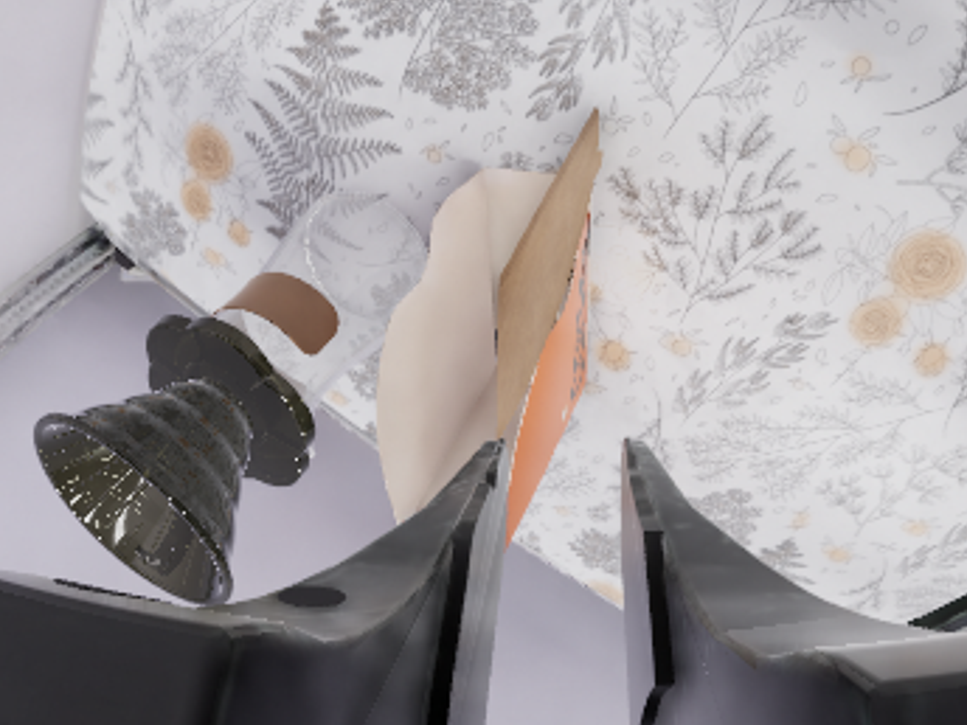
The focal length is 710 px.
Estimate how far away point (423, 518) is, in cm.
9.9
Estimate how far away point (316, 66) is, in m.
0.33
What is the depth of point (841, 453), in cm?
38.7
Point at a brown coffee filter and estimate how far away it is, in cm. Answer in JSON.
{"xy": [529, 307], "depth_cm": 30.5}
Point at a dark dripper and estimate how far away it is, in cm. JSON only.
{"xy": [158, 510], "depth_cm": 28.1}
